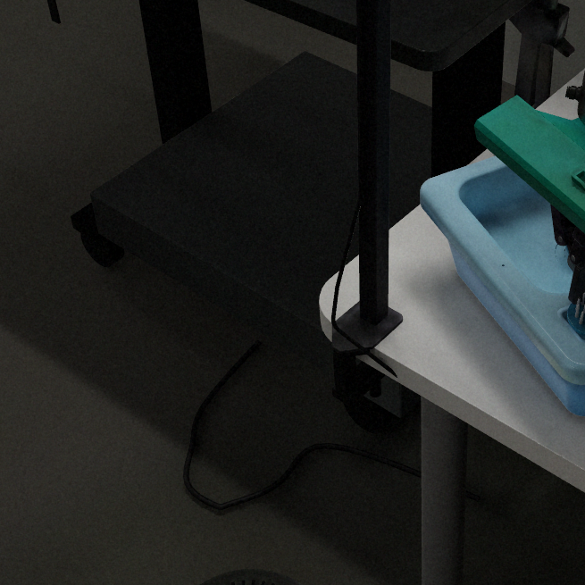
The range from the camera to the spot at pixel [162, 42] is 2.06 metres.
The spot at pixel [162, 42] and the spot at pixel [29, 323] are 0.52 metres apart.
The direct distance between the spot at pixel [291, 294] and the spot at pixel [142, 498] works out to 0.37 metres.
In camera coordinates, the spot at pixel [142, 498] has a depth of 1.84 metres.
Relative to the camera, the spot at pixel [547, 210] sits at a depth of 1.18 metres.
